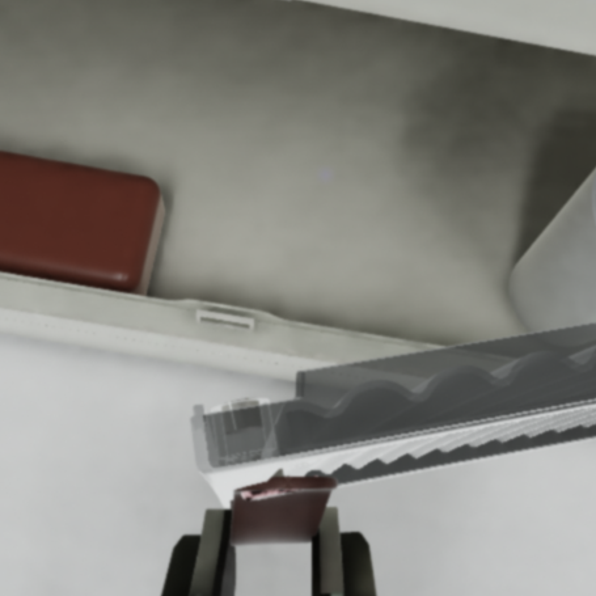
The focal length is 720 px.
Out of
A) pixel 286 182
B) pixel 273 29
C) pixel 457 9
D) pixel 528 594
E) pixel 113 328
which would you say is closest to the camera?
pixel 457 9

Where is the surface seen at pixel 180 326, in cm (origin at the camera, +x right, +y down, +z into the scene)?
(-4.8, 1.2, 29.2)

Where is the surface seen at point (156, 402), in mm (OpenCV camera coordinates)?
(-64, 47, 328)

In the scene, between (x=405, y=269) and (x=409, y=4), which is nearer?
(x=409, y=4)

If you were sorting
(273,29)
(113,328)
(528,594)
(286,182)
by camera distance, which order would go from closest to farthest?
1. (113,328)
2. (528,594)
3. (286,182)
4. (273,29)

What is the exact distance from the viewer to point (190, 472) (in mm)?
320

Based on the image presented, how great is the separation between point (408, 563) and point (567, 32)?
0.269m

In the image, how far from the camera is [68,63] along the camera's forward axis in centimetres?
36.7

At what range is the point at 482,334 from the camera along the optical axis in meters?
0.343

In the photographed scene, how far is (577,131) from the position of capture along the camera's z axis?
1.251ft

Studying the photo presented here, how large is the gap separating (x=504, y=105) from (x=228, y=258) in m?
0.171

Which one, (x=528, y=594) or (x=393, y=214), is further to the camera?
(x=393, y=214)

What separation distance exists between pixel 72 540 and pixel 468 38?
1.054 ft

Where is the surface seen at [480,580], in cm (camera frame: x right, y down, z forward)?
(8.0, 12.4, 31.6)

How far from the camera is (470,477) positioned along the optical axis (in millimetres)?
329

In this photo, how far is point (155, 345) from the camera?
1.010ft

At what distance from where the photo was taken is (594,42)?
3.75 inches

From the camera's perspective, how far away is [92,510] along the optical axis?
1.022 feet

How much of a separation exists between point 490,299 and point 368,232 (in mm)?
68

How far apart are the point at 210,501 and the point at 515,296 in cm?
16.9

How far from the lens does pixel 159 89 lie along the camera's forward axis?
1.204ft

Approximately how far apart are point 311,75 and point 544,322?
0.571 feet

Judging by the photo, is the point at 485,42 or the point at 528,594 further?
the point at 485,42
